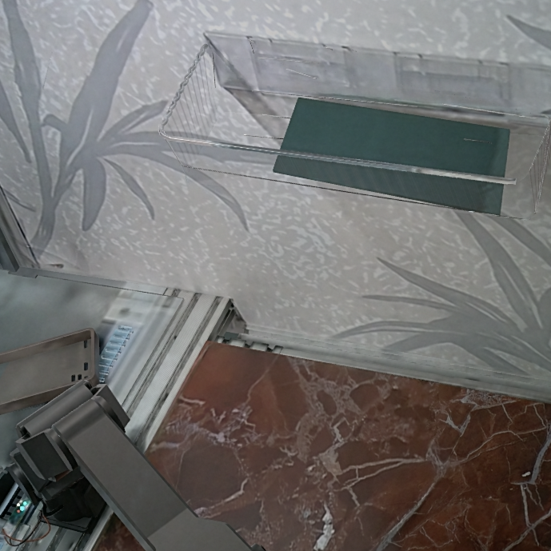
Operator: I need to know: is the clear basket at (247, 155) nearer the camera than the point at (265, 452) is? Write 1 for yes and 0 for no.
Robot: 1
Operator: Are the camera and the brown rectangular tray at (30, 381) separated by more than 2 m? Write 1 for yes and 0 for no.
Robot: 0
Operator: Distance from camera to the point at (492, 444): does it exceed 3 m? Write 1 for yes and 0 for no.
Robot: 0
Operator: How far from the camera would you say the point at (311, 158) is? Answer in m. Round it. Tell me briefly.
Robot: From the viewpoint of this photo, the point at (311, 158) is 1.1 m away.
